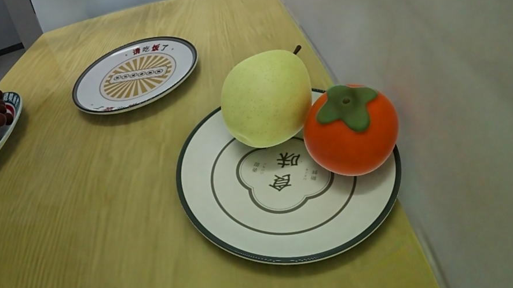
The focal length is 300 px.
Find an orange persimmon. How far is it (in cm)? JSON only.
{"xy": [350, 115], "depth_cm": 19.4}
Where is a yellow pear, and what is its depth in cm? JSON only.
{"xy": [279, 103], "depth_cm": 21.5}
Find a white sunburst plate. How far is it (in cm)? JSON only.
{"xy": [98, 84], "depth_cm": 37.6}
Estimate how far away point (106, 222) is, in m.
0.216
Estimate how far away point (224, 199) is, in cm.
22.1
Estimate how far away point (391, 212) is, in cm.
19.9
